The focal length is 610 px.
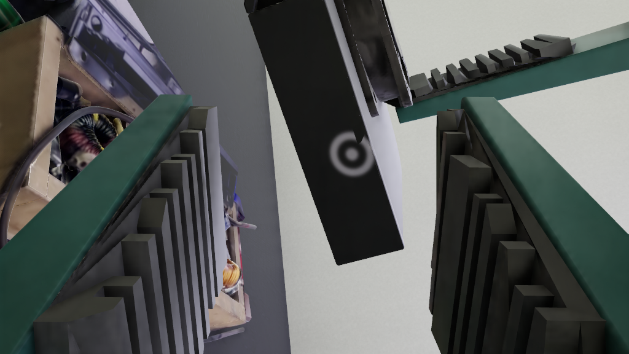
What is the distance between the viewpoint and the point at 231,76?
0.810m

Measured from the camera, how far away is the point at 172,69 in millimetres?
621

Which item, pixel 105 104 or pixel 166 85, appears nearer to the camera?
pixel 105 104

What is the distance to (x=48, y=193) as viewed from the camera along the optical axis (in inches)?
11.73

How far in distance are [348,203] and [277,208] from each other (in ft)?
2.375

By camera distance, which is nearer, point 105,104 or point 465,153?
point 465,153

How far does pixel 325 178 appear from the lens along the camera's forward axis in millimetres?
128

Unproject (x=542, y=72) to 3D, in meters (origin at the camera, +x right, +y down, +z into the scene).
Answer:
(0.055, -0.025, 0.147)

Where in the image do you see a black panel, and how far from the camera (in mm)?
(335,52), 119 mm

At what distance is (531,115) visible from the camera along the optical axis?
0.798 m

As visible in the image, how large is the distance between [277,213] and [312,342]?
192mm

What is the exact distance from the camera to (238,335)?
0.594m

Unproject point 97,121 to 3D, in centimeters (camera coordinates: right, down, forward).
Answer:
(-13.2, -3.4, 36.8)

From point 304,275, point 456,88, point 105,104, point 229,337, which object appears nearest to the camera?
point 456,88

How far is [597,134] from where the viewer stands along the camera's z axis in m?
0.753

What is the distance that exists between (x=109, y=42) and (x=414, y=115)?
1.105 ft

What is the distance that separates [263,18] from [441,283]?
0.236 feet

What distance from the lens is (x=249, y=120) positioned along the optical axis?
83.3cm
